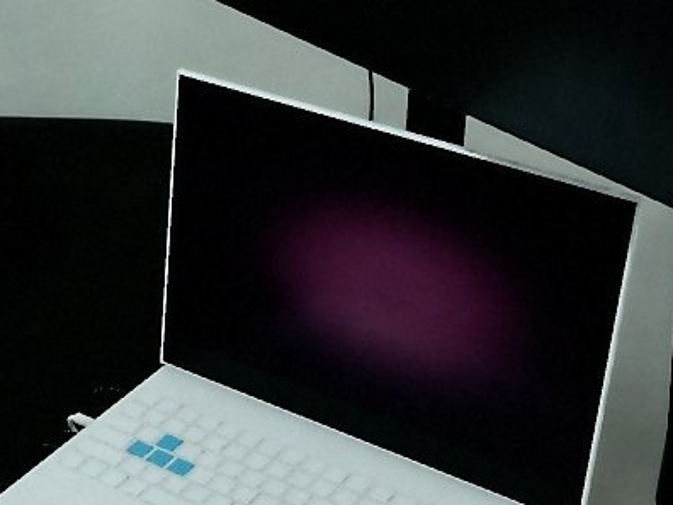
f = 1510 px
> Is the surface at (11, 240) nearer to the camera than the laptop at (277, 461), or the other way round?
the laptop at (277, 461)
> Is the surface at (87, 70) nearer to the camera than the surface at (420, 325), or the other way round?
the surface at (420, 325)
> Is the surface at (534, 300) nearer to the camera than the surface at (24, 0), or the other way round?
the surface at (534, 300)
